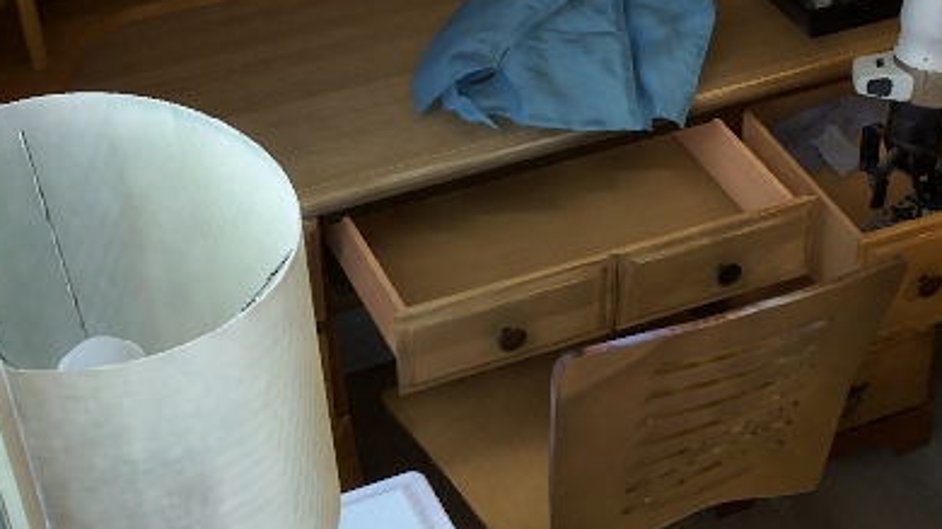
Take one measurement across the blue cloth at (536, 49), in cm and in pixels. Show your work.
Real size ≈ 34.6 cm
Edge pixels: (425, 49), (707, 49)
Size in the image = 707 − 425 = 282 px
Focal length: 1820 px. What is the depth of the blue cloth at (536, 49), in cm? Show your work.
Distance from the camera = focal length × real size ÷ size in the image = 1820 × 34.6 ÷ 282 = 223.3 cm
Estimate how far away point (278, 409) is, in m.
1.06
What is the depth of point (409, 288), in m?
2.10
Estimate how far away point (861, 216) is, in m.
2.31
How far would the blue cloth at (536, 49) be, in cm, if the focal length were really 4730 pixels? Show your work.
Distance from the camera = focal length × real size ÷ size in the image = 4730 × 34.6 ÷ 282 = 580.3 cm
